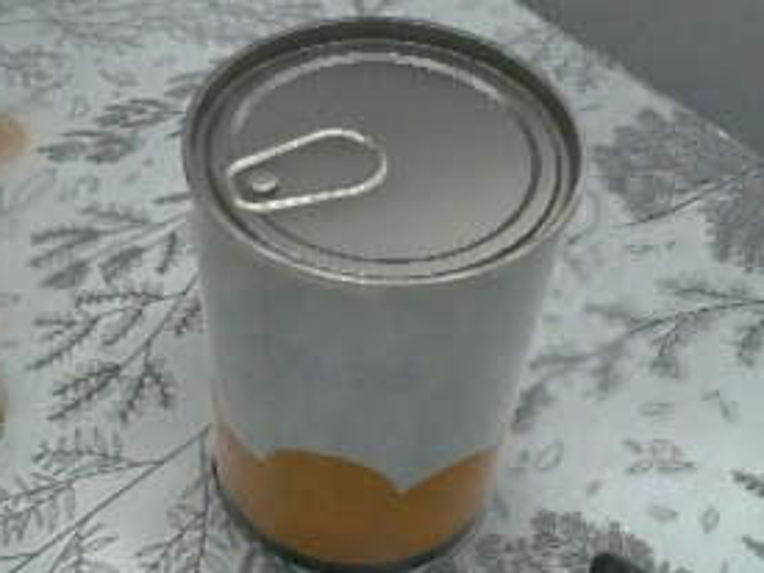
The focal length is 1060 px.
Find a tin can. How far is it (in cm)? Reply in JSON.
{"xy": [434, 223], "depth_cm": 18.9}
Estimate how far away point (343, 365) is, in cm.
19.3
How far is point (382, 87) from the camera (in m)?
0.212
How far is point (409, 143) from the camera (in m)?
0.202
